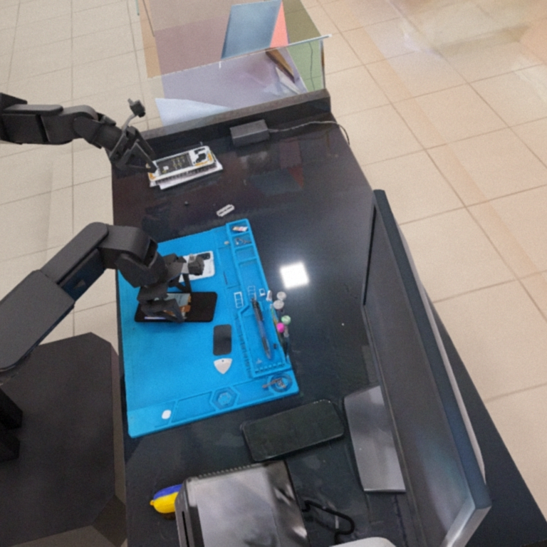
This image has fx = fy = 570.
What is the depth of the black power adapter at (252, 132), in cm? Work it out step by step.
True span: about 9.4 cm
Edge pixels: (232, 137), (267, 129)
Span in the image = sqrt((267 - 232)^2 + (137 - 129)^2) = 36 px
Depth = focal length * true span / span in the image = 570 * 9.4 / 36 = 148.8 cm
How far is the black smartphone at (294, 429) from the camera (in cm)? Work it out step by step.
True span: about 15.5 cm
Edge pixels: (248, 445), (337, 416)
Span in the image = sqrt((337 - 248)^2 + (445 - 416)^2) = 94 px
Depth = focal length * true span / span in the image = 570 * 15.5 / 94 = 94.0 cm
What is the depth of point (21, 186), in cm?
278.0
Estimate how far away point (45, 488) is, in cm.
149.6
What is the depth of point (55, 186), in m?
2.743
